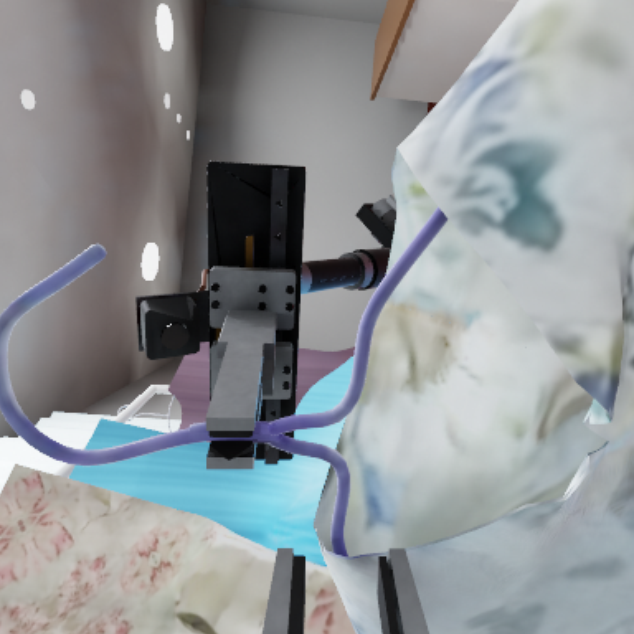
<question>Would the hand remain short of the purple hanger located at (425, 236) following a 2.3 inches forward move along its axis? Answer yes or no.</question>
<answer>No.</answer>
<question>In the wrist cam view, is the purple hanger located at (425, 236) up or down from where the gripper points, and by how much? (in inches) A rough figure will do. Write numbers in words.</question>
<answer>Up three inches.</answer>
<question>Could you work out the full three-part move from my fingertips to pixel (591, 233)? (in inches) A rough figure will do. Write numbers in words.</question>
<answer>Right two inches, up three inches, forward zero inches.</answer>
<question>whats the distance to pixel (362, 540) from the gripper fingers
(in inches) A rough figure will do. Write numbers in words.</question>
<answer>Two inches.</answer>
